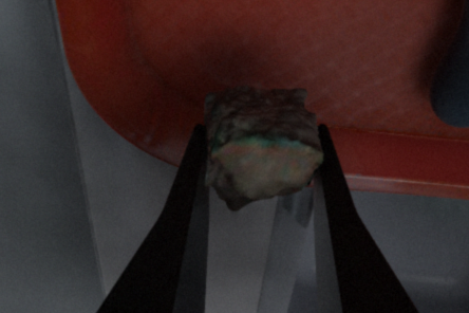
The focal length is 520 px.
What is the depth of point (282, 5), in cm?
16.1
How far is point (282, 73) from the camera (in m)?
0.178
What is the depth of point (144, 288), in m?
0.104
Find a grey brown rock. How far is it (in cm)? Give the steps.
Pixel: (240, 158)
Endpoints: (208, 148), (322, 148)
Size in the image = 322 − 208 = 114 px
Actual size ≈ 2.8 cm
Depth = focal length × actual size ÷ size in the image = 520 × 2.8 ÷ 114 = 12.8 cm
